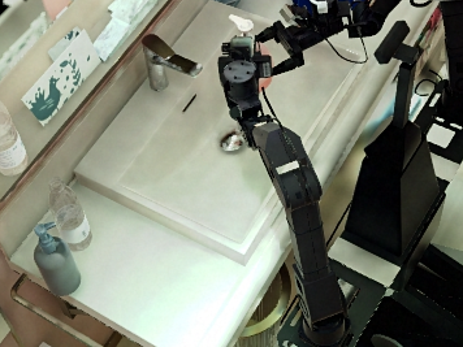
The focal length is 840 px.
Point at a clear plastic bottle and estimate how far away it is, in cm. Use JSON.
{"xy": [78, 226], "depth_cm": 172.0}
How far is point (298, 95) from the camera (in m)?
2.004
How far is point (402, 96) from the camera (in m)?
1.544
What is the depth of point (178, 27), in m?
2.079
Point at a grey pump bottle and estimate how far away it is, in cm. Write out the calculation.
Pixel: (52, 267)
Endpoints: (41, 274), (73, 259)
Size in pixels = sqrt((73 - 41)^2 + (274 - 259)^2) = 35 px
Real size ≈ 6.8 cm
Distance from the camera = focal length * real size / size in pixels = 840 * 6.8 / 35 = 163.2 cm
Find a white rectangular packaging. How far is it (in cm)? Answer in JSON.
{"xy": [70, 73], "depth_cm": 163.1}
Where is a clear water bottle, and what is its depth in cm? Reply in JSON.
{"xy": [11, 157], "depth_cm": 150.3}
